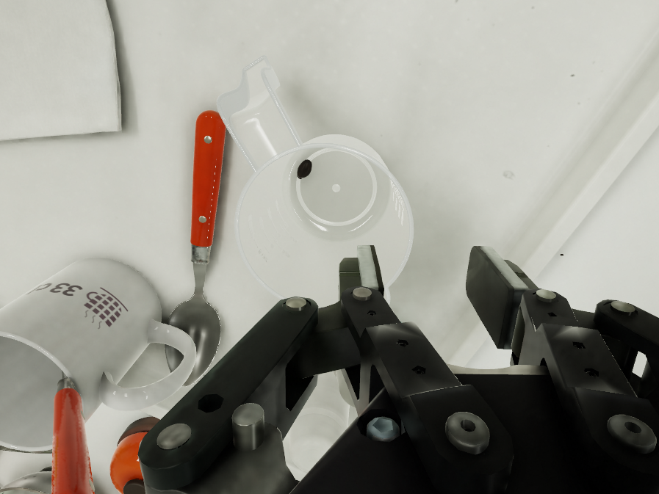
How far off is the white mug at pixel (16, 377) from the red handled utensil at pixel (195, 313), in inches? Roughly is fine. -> About 4 in
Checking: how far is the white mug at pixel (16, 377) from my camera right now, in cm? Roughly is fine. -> About 28 cm
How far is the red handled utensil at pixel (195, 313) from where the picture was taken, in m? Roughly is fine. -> About 0.32 m
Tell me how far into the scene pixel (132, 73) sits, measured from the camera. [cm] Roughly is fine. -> About 26 cm
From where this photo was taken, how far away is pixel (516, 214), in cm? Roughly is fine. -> About 27 cm
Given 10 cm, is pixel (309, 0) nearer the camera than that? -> No
